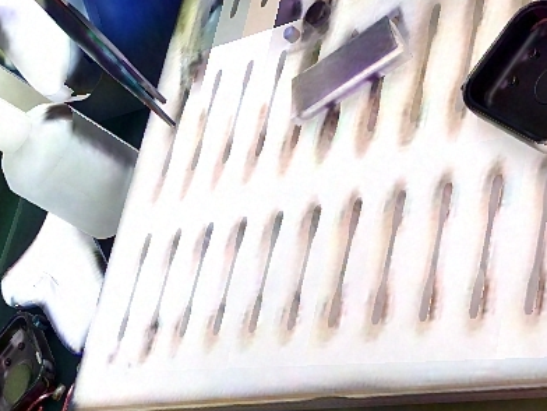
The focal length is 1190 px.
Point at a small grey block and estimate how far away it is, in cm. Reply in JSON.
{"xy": [388, 51], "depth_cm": 37.9}
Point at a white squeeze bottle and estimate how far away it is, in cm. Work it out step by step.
Position in the image: (69, 162)
Opposite edges: (48, 212), (98, 124)
Span in the image = √((98 − 48)² + (212 − 124)²) = 101 px
Actual span ≈ 3.9 cm
Distance from the camera = focal length × actual span / span in the image = 1190 × 3.9 / 101 = 46.0 cm
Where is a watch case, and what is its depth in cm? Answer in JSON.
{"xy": [4, 375], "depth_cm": 49.7}
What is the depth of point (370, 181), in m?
0.368
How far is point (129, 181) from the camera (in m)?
0.468
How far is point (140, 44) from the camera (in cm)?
48.1
